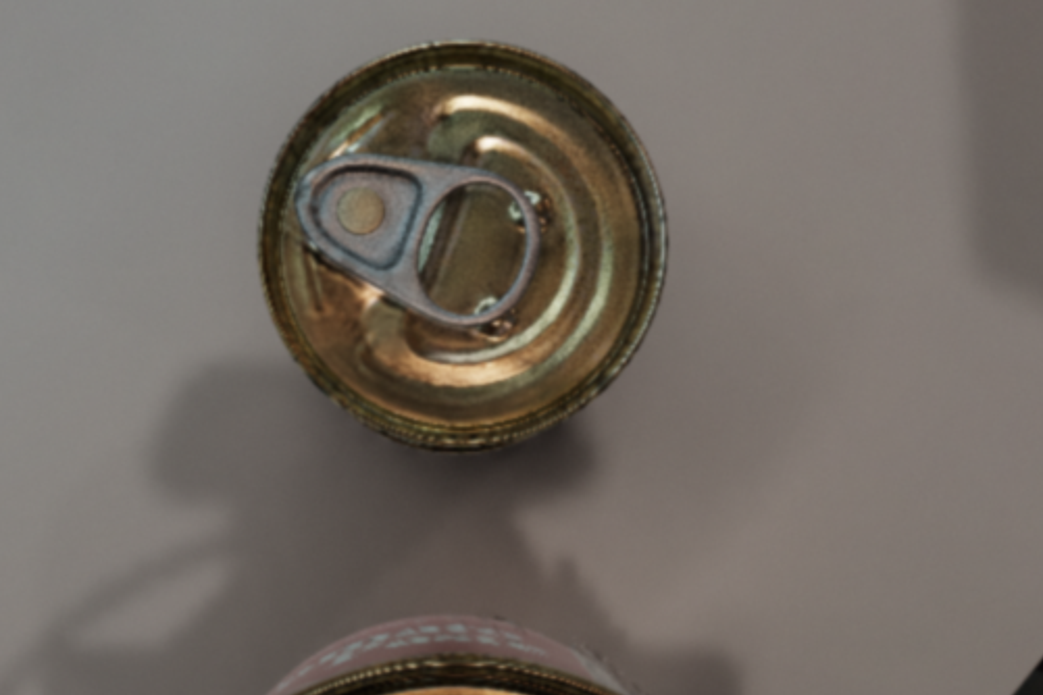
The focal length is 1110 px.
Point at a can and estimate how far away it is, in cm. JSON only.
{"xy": [515, 263], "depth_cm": 15.1}
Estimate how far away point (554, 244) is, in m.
0.151
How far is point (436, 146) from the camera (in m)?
0.151
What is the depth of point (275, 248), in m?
0.151
